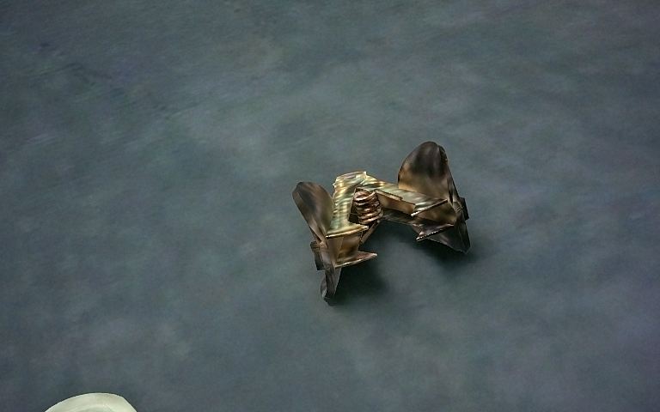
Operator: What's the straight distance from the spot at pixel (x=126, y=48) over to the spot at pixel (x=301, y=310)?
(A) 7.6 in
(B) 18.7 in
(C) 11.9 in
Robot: A
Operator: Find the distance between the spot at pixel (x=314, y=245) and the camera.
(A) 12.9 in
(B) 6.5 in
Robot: A
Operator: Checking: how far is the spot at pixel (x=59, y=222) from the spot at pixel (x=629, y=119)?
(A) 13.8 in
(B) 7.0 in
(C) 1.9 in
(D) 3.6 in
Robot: B
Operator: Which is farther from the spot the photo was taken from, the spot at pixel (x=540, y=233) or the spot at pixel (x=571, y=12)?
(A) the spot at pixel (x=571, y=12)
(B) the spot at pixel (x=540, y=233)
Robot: A
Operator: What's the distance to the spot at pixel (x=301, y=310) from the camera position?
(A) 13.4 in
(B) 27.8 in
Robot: A
